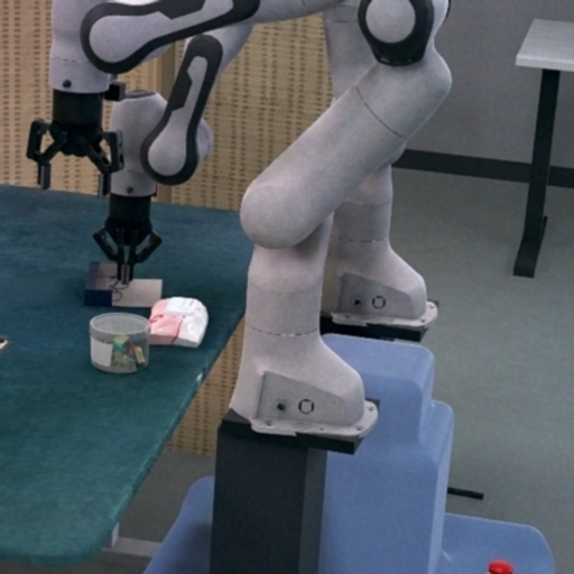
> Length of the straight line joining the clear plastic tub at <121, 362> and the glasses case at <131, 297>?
36 centimeters
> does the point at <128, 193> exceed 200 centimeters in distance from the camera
Yes
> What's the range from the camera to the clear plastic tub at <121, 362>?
272 centimeters
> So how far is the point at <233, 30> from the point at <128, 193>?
35 centimeters
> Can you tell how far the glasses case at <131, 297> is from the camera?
306 centimeters
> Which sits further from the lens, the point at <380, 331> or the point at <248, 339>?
The point at <380, 331>
